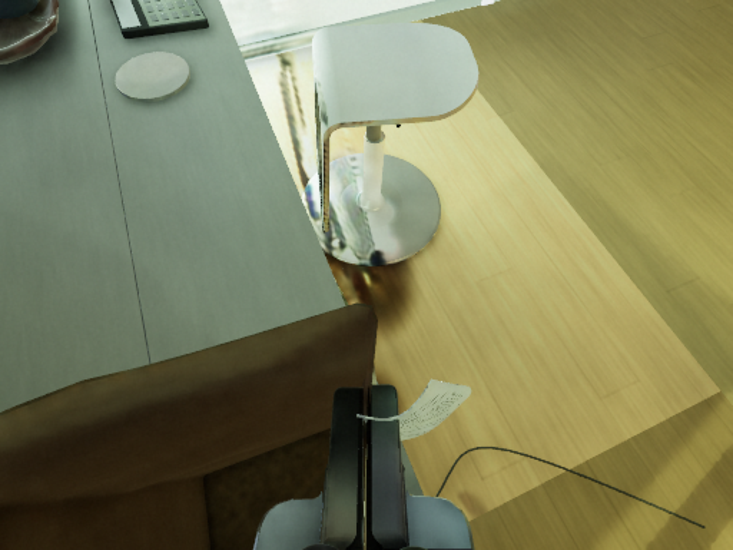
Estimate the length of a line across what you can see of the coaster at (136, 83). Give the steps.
Actual size: about 11.8 cm
Opposite edges: (116, 76), (190, 76)
Size in pixels = 190 - 116 = 74 px
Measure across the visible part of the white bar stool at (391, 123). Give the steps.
Actual size: about 69.9 cm
Opposite edges: (382, 266), (398, 23)
Size in pixels = sqrt((398 - 382)^2 + (266 - 23)^2) = 244 px
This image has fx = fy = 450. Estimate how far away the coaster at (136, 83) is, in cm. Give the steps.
Distance from the camera = focal length * actual size / size in pixels = 450 * 11.8 / 74 = 71.8 cm
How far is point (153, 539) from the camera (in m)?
0.304
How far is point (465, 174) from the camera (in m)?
1.687
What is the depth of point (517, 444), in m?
1.217
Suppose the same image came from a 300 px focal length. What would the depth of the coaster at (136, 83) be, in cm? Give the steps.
Distance from the camera = focal length * actual size / size in pixels = 300 * 11.8 / 74 = 47.8 cm
